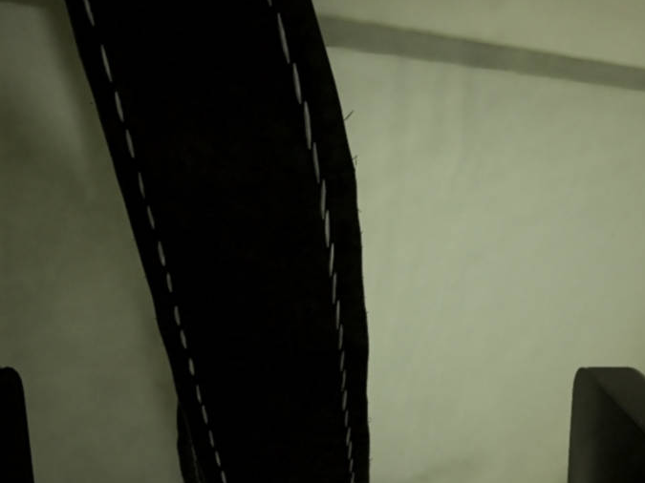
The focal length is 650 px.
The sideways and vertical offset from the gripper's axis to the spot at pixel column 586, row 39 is 65 mm to the right and 60 mm up.
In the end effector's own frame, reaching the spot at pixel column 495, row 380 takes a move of 70 mm to the right, 81 mm down and 220 mm forward.
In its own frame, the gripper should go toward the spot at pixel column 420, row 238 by 26 mm to the right and 1 mm up.
